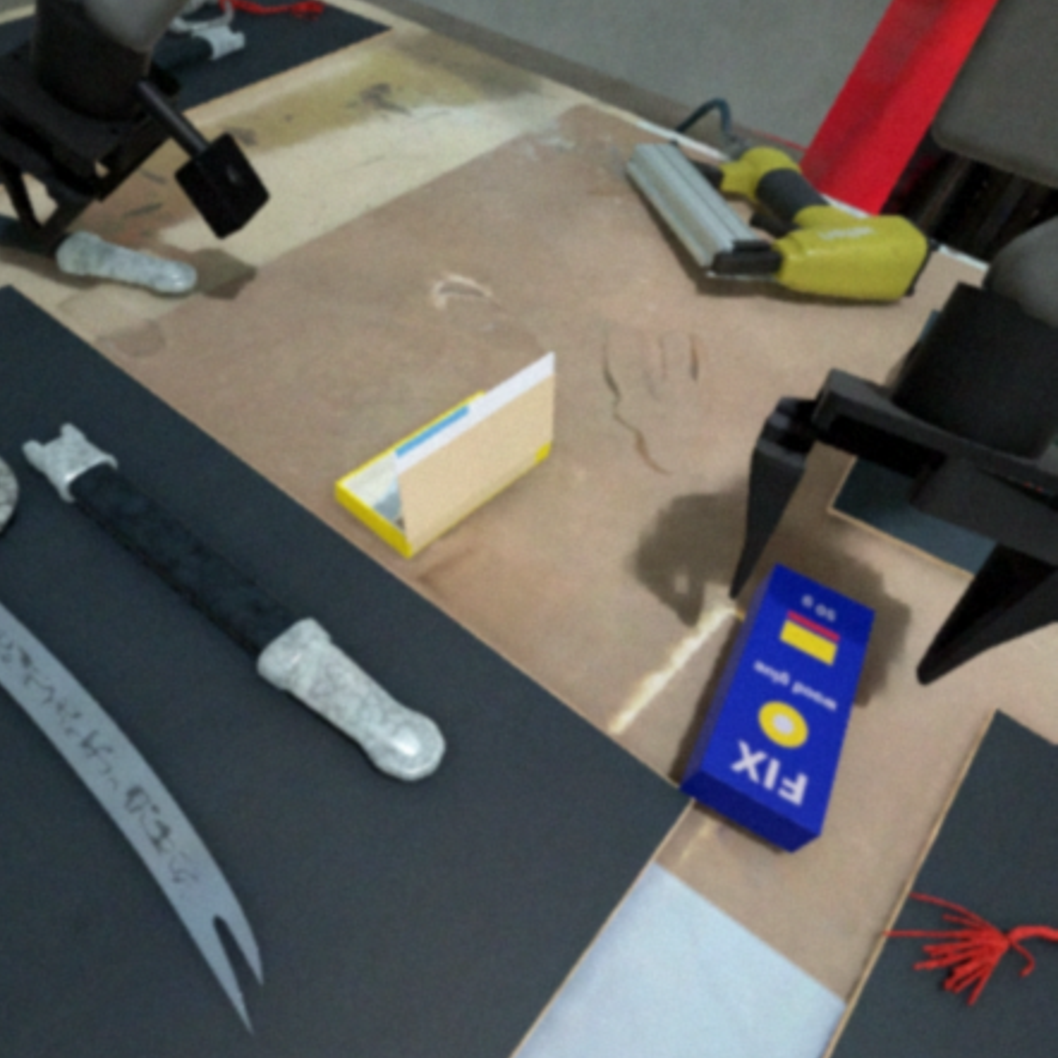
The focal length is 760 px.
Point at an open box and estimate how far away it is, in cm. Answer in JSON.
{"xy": [463, 441], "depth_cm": 38.1}
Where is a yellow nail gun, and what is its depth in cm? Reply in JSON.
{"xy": [812, 230], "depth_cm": 54.9}
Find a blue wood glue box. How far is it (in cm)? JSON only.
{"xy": [776, 657], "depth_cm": 34.9}
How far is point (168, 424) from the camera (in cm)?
43.5
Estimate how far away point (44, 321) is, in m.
0.481
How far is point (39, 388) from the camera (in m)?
0.445
